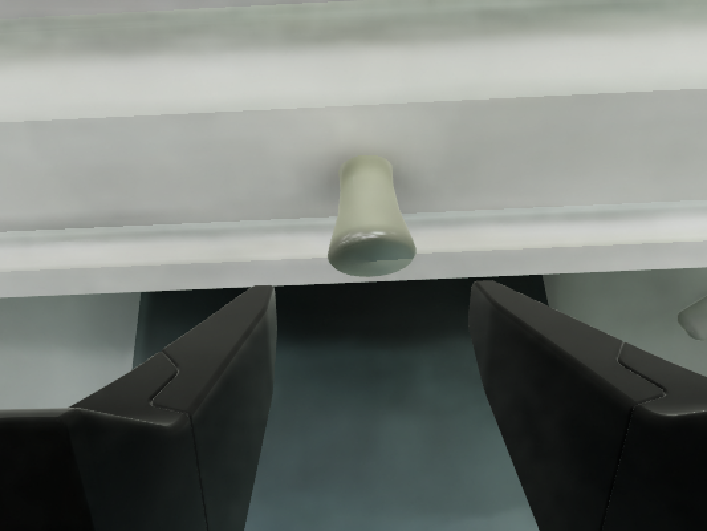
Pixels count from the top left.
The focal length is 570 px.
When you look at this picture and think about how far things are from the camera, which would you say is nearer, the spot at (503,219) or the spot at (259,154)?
The spot at (259,154)
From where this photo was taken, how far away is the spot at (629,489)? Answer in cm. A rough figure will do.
Roughly 7cm
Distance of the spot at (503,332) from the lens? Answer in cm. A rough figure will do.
Roughly 9cm
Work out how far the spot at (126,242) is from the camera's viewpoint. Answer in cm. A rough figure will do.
Roughly 17cm
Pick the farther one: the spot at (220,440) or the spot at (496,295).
The spot at (496,295)
